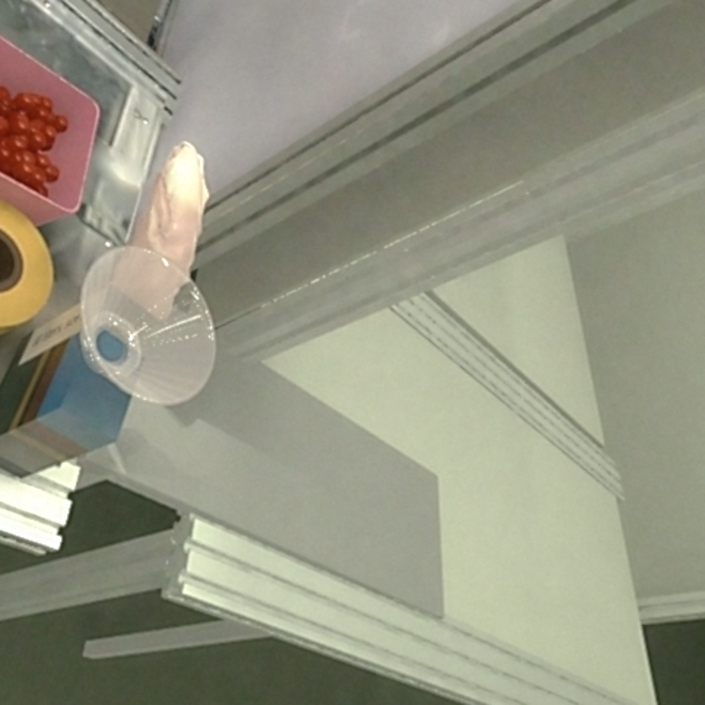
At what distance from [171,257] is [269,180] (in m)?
0.13

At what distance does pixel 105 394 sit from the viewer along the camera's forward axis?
0.50 meters

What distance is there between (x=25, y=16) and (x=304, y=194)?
1.243 feet

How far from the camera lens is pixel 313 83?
67.7 centimetres

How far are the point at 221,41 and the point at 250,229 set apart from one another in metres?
0.36

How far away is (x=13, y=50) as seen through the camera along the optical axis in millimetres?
593

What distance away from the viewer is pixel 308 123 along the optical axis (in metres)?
0.65

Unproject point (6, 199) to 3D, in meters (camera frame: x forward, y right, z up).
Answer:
(0.574, -0.286, 0.127)

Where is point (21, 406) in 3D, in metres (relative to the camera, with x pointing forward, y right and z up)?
(0.518, -0.241, -0.039)

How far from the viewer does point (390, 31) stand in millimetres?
630

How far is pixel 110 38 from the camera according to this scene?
0.82 meters

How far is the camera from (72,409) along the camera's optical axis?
18.83 inches

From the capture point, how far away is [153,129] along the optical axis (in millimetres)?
823
